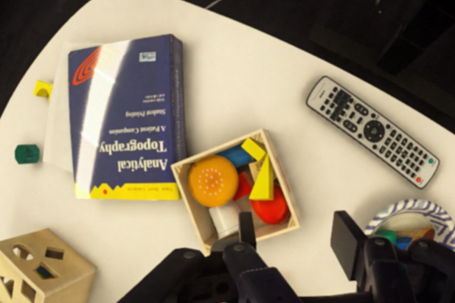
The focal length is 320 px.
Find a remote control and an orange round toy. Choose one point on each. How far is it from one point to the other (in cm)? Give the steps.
Remote control: at (348, 118), depth ≈ 40.3 cm
Orange round toy: at (212, 175), depth ≈ 41.7 cm
Difference across the image ≈ 19.3 cm
Depth difference = 41.7 - 40.3 = 1.4 cm
Total distance = √(difference across the image² + depth difference²) = √(19.3² + 1.4²) = 19.4 cm
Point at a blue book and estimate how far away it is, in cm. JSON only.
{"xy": [112, 79], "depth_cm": 46.3}
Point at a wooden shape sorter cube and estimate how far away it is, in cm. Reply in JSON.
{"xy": [70, 294], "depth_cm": 46.6}
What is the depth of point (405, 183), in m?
0.399
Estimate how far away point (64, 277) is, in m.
0.454
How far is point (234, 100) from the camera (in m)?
0.466
